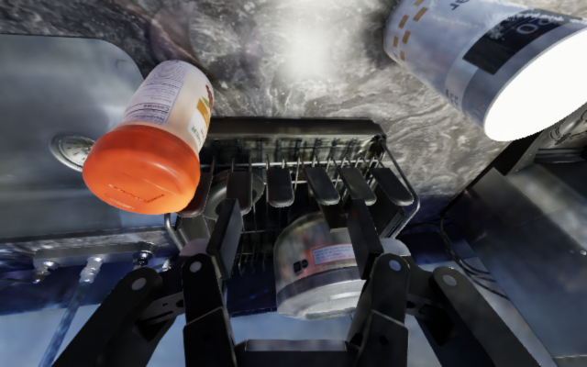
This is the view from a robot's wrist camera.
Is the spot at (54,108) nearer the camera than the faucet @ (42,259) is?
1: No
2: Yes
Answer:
2
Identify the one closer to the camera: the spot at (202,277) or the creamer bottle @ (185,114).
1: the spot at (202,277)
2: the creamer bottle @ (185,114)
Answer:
1
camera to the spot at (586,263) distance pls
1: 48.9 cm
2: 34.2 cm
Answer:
2
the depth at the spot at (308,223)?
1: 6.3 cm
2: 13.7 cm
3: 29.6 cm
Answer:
3
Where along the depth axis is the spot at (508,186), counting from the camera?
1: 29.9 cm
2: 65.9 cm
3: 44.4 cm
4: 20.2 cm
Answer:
3
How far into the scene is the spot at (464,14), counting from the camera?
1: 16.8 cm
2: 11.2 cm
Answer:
1
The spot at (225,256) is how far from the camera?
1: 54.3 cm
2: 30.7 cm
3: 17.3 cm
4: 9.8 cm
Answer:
4
